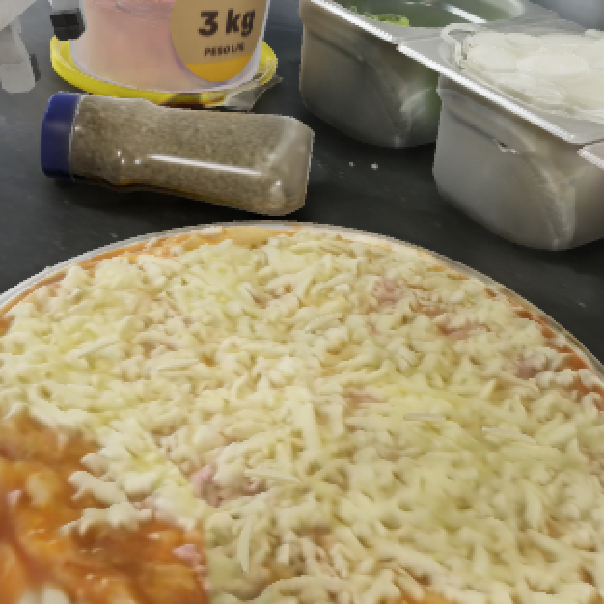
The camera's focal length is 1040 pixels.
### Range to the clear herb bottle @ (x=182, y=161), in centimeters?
~64.7 cm

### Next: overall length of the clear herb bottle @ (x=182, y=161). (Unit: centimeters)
~15.0 cm

